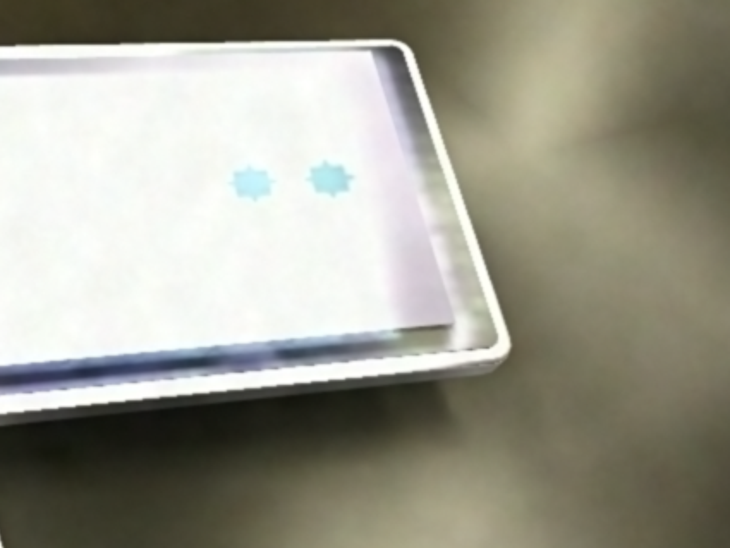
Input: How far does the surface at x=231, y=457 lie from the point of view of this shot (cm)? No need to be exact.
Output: 36 cm, roughly.
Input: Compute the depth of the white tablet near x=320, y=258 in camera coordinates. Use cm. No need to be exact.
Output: It's roughly 37 cm from the lens.
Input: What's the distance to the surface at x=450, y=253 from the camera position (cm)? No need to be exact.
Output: About 39 cm from the camera.
